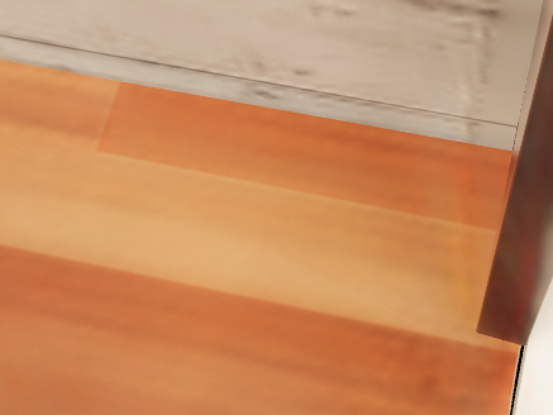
### Is the surface at (3,297) less than 10 cm out from the lens?
a) No
b) Yes
a

### Kindly provide the distance between the surface at (156,28) and the surface at (287,210).
a) 5.3 cm
b) 10.5 cm
c) 21.1 cm
a

### Tell me if the surface at (287,210) is nearer to the camera than 40 cm.
a) Yes
b) No
a

### Tell me the distance between the camera and the surface at (156,28).
a) 41.4 cm
b) 72.2 cm
c) 23.7 cm
c

